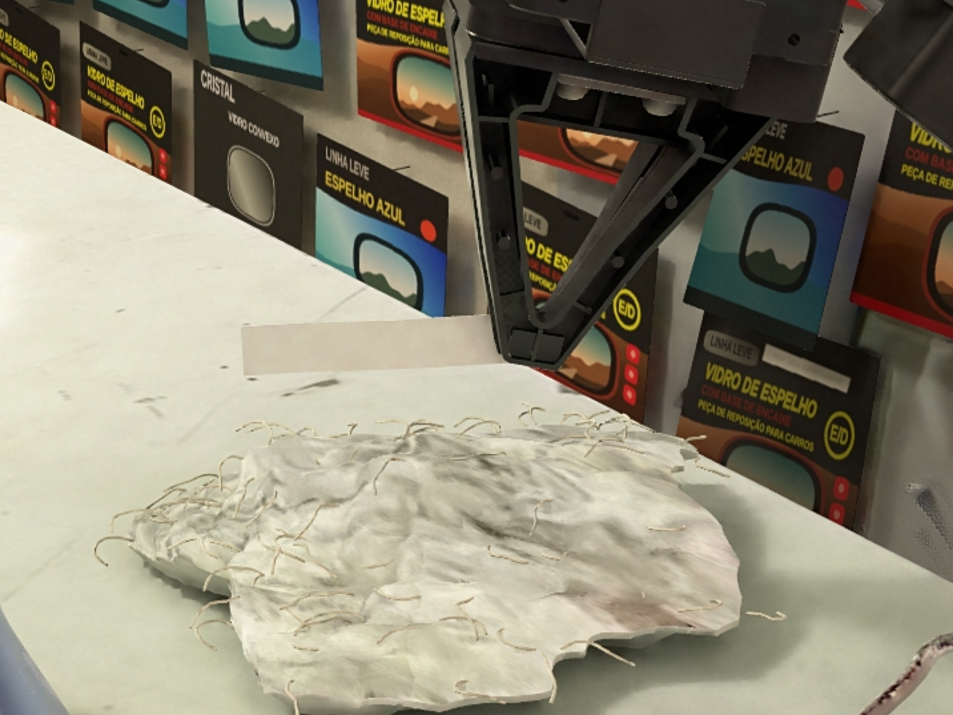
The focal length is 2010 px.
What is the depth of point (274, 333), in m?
0.445
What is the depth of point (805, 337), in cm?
160.6
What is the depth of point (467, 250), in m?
2.066
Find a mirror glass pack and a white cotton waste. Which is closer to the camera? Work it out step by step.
Mirror glass pack: at (772, 227), depth: about 161.2 cm
White cotton waste: at (490, 569), depth: about 42.3 cm
Compare the depths: 42.3 < 161.2
Closer: white cotton waste
